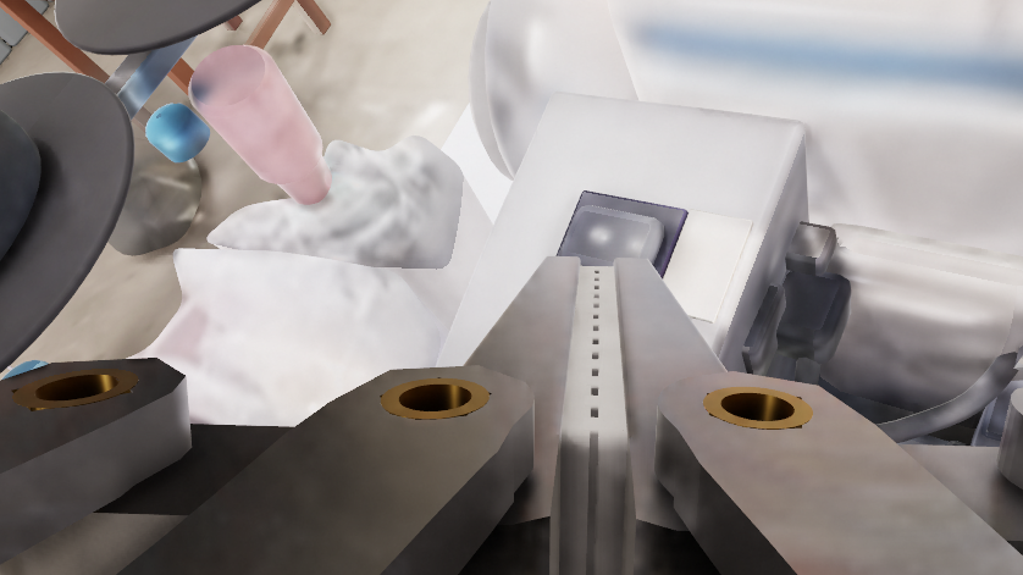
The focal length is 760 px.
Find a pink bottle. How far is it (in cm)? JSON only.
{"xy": [272, 123], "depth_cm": 30.3}
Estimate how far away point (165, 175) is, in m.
1.771
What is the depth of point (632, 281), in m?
0.089
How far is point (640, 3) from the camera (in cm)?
14.3
